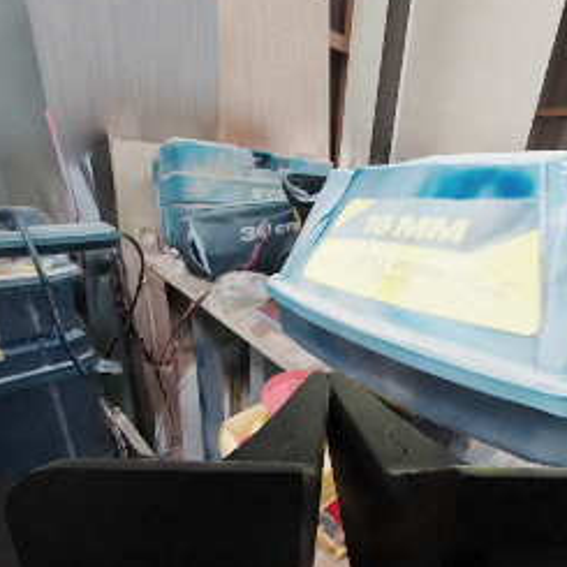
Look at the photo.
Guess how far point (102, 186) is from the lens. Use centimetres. around 92.9 cm
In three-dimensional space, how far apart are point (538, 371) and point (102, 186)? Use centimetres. around 99.3 cm
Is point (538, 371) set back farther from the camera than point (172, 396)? no
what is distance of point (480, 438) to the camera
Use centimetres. around 11.4 cm
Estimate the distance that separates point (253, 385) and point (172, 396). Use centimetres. around 51.4 cm
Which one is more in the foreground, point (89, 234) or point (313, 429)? point (313, 429)
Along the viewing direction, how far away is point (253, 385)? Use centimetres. around 65.1 cm
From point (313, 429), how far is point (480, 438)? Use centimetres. around 8.7 cm
